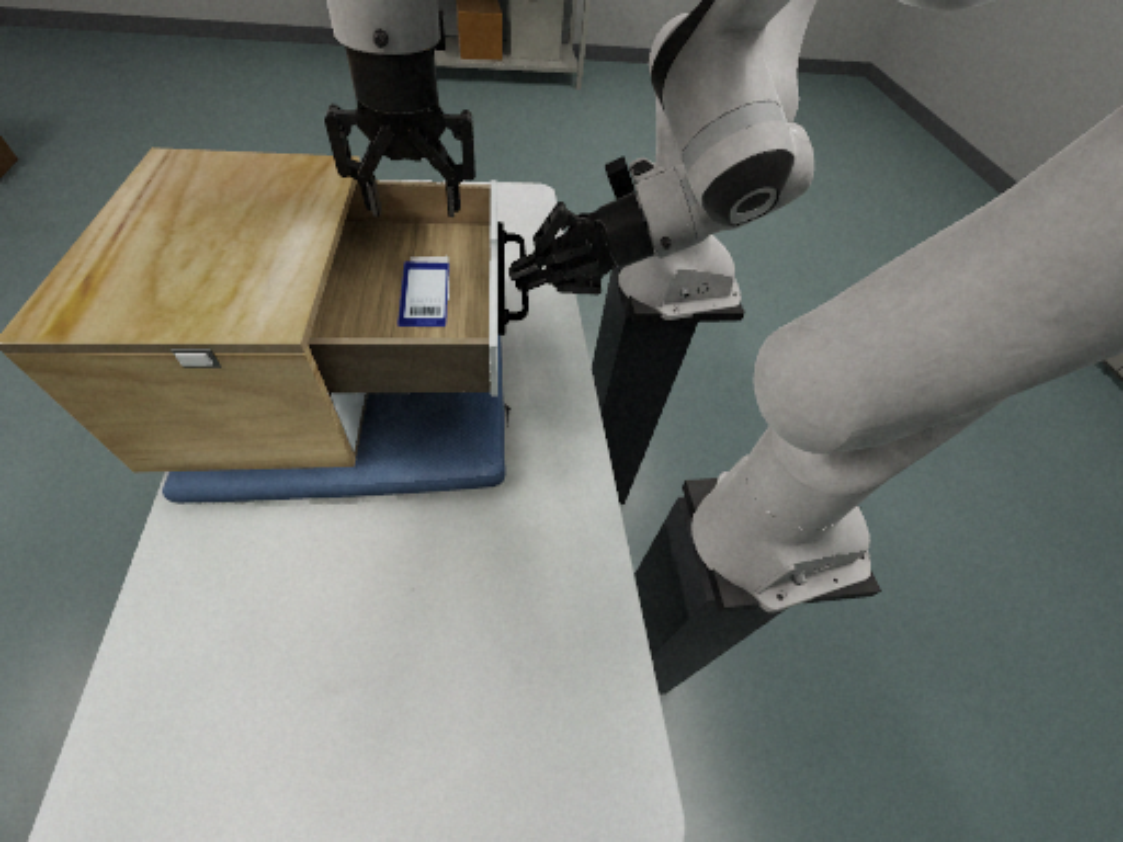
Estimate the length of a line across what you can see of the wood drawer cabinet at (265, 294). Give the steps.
Actual size ~ 39.3 cm
Edges: (258, 468), (271, 153)
Size in the image = sqrt((271 - 258)**2 + (468 - 153)**2) = 315 px
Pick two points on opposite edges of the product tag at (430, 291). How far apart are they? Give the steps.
Actual size ~ 5.7 cm
Edges: (401, 291), (449, 291)
Size in the image = 449 - 401 = 48 px
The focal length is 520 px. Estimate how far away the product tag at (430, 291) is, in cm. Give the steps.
Depth = focal length * actual size / size in the image = 520 * 5.7 / 48 = 61.8 cm
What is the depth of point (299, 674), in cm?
53.4
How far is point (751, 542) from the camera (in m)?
0.569
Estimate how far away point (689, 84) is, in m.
0.466
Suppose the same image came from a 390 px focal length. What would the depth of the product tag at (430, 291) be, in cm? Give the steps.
Depth = focal length * actual size / size in the image = 390 * 5.7 / 48 = 46.3 cm
